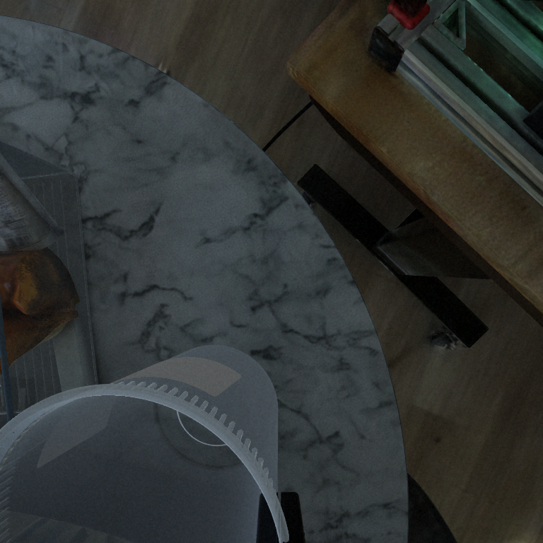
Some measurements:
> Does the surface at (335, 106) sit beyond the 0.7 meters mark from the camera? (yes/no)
No.
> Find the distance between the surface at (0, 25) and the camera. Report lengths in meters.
0.416
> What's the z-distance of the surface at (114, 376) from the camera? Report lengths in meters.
0.405
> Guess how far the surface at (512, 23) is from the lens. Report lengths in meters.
0.366
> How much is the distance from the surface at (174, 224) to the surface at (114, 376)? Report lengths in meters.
0.172
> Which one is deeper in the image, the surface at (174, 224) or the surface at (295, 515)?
surface at (174, 224)
